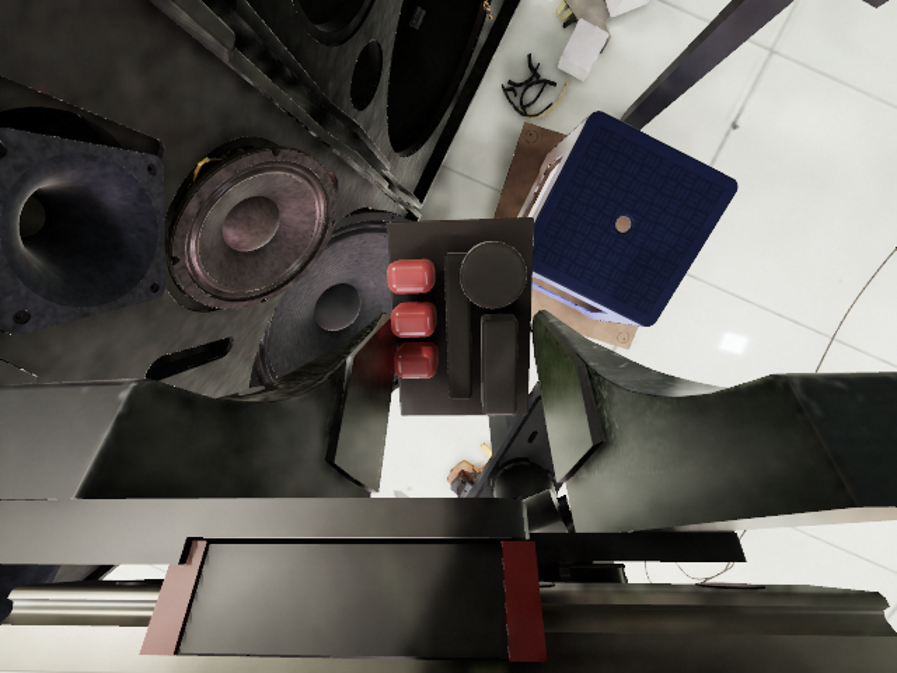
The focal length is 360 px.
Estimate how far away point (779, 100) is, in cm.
81.1
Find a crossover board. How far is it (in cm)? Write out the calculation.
Pixel: (439, 310)
Opposite edges: (460, 220), (460, 416)
Apparent span = 416 - 220 = 196 px
Real span ≈ 8.4 cm
Depth = focal length · real span / apparent span = 360 · 8.4 / 196 = 15.4 cm
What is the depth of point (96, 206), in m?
0.211
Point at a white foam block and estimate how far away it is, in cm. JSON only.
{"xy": [578, 51], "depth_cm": 75.9}
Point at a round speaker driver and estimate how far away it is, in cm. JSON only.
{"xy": [264, 236], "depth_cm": 34.6}
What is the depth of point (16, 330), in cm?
17.3
